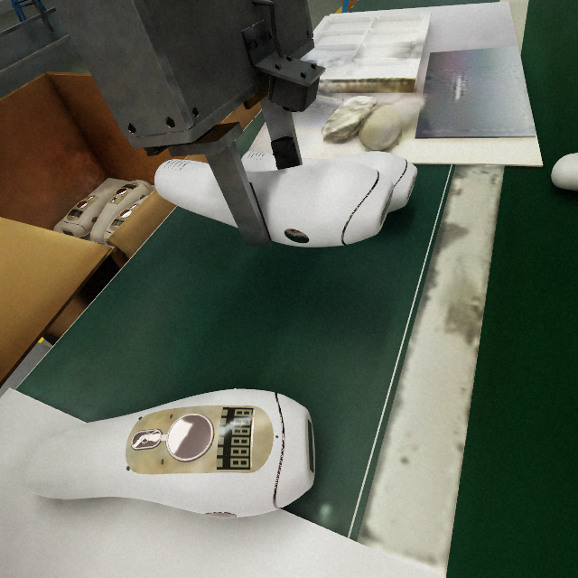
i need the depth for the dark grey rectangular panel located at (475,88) 52.9 centimeters.
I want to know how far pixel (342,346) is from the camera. 30.7 centimeters.
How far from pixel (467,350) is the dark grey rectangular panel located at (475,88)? 42.7 centimeters.
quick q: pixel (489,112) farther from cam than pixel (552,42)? No.
